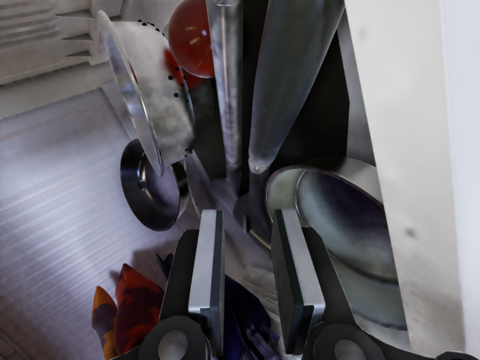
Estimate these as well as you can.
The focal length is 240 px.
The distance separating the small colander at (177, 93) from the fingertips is 8cm.
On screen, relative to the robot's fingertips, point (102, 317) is lower.
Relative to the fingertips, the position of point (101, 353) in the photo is lower.
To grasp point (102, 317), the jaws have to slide left.
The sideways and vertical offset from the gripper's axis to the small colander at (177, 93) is 4cm left and 3cm up.
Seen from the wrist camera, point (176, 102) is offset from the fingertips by 4cm left.
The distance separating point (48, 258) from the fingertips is 26cm.
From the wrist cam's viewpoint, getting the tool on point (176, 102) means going up.
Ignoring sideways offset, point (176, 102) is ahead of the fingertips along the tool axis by 7cm.
